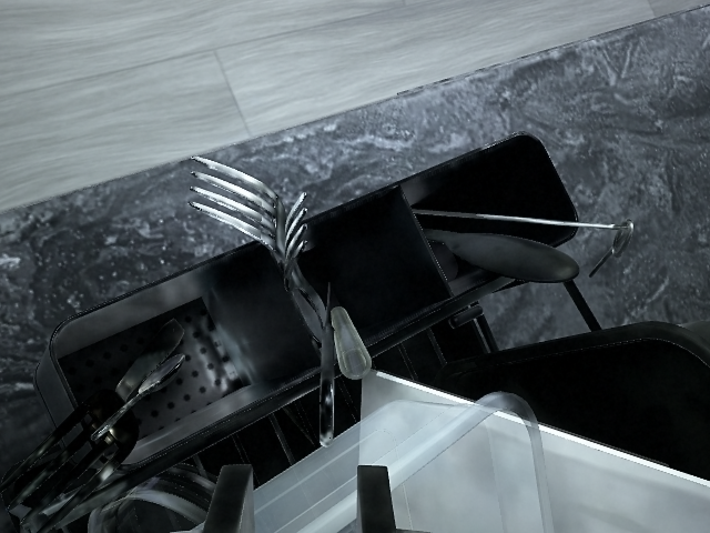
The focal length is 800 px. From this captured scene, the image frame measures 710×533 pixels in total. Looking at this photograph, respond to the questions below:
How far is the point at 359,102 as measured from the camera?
160.8cm

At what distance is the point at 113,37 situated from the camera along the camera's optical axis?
139.5 centimetres

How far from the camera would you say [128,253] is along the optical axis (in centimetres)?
45.9

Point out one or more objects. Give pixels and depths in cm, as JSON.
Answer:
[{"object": "metal utensil", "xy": [325, 441], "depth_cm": 23.0}, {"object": "dark utensil", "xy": [524, 257], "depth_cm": 36.8}, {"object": "fork", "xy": [275, 247], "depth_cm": 30.0}]

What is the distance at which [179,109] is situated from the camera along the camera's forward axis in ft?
4.67

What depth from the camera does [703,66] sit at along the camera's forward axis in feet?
2.43

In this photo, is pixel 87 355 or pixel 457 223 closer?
pixel 87 355

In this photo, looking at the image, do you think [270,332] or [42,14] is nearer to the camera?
[270,332]

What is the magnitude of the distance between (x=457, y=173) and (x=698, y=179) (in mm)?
358

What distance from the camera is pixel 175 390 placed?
0.40 metres

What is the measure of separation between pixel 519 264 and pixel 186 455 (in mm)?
168

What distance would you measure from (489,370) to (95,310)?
249 mm

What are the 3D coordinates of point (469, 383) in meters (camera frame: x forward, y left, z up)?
(0.462, -0.066, -0.067)

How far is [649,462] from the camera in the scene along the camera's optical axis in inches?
12.76

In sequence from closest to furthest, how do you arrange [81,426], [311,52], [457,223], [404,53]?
[81,426] < [457,223] < [311,52] < [404,53]

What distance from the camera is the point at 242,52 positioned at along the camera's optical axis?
1.51 meters

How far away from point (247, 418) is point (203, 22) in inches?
51.03

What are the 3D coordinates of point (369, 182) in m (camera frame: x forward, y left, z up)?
(0.546, -0.010, 0.057)
